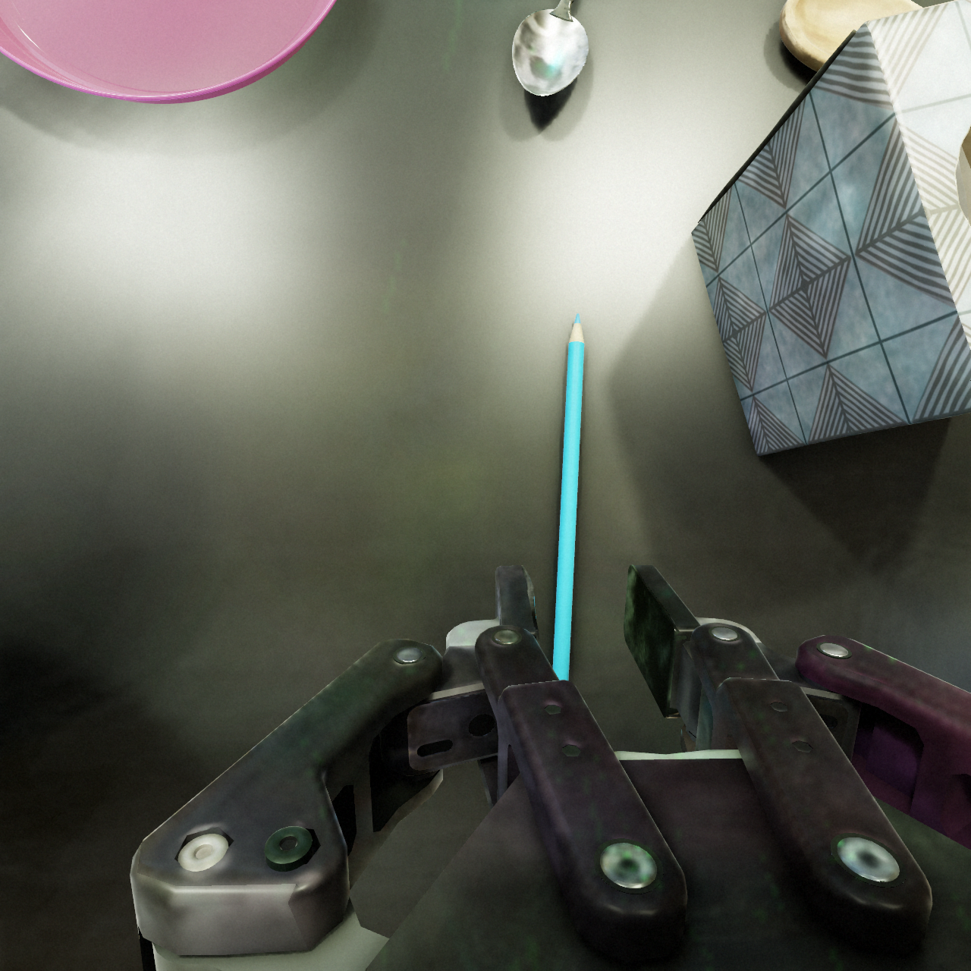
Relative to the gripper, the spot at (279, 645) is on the left.
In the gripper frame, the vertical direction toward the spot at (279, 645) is down.
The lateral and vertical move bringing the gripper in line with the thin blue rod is 1.0 inches right and 1.5 inches up.
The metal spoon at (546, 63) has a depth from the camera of 11.9 inches.
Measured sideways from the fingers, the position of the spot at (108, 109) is 7.4 inches left.
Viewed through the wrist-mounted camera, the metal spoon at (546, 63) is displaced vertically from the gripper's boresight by 7.5 inches up.
